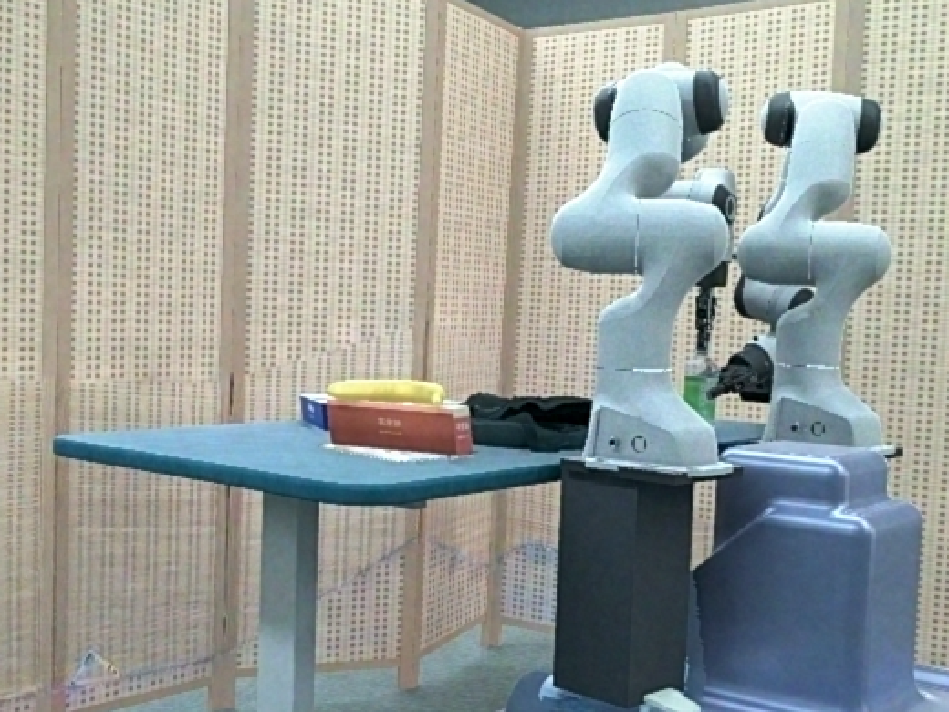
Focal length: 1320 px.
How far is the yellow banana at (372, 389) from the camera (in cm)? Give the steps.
True size ≈ 18.9 cm
Edge pixels: (326, 387), (445, 394)
Apparent size = √((445 - 326)² + (394 - 387)²) = 119 px
Distance = focal length × true size / apparent size = 1320 × 18.9 / 119 = 209.6 cm
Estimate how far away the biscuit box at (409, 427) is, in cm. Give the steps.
True size ≈ 23.2 cm
Edge pixels: (328, 423), (470, 431)
Apparent size = √((470 - 328)² + (431 - 423)²) = 142 px
Distance = focal length × true size / apparent size = 1320 × 23.2 / 142 = 215.7 cm
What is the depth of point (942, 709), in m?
2.007
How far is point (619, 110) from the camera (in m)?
2.006
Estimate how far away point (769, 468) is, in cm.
196.3
